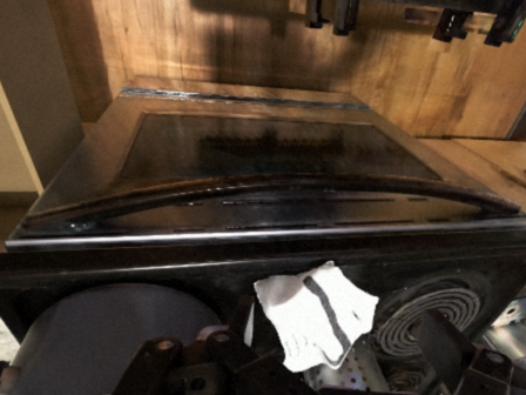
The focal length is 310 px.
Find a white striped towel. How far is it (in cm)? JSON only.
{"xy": [311, 327], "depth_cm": 34.0}
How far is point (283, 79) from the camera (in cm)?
109.5
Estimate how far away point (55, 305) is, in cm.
30.7
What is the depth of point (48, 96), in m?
0.526
